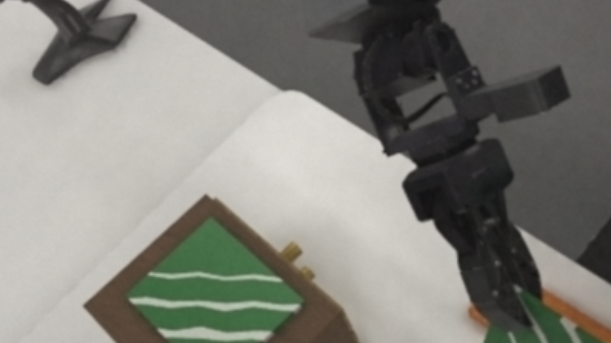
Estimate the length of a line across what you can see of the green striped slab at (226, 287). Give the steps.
Real size ≈ 12.0 cm
Edges: (170, 342), (258, 258)
Size in pixels = sqrt((258 - 170)^2 + (342 - 258)^2) = 122 px
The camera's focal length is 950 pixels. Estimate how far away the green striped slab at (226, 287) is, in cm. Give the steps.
Distance from the camera = focal length * real size / size in pixels = 950 * 12.0 / 122 = 93.4 cm
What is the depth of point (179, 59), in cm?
138.0
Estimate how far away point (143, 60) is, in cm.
139.6
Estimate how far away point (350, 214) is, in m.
1.119
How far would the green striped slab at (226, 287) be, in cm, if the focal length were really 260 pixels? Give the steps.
Distance from the camera = focal length * real size / size in pixels = 260 * 12.0 / 122 = 25.6 cm
